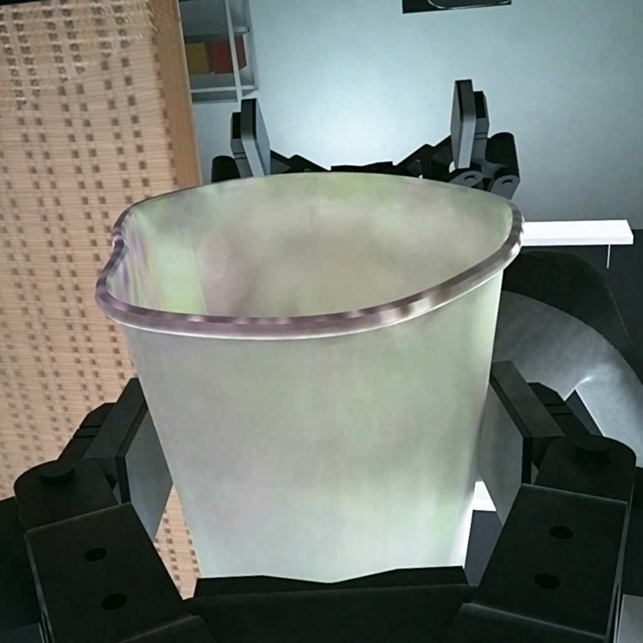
pixel (552, 255)/the white cup at (312, 305) farther from lens	pixel (552, 255)
pixel (269, 563) camera depth (millimeters)	122
depth difference (pixel (525, 349) farther than pixel (479, 191)) (millimeters)	355
estimated depth of pixel (179, 318) (millimeters)	96
the white cup at (312, 305)–pixel (172, 234) distance (millimeters)	35
depth at pixel (218, 188) (millimeters)	157
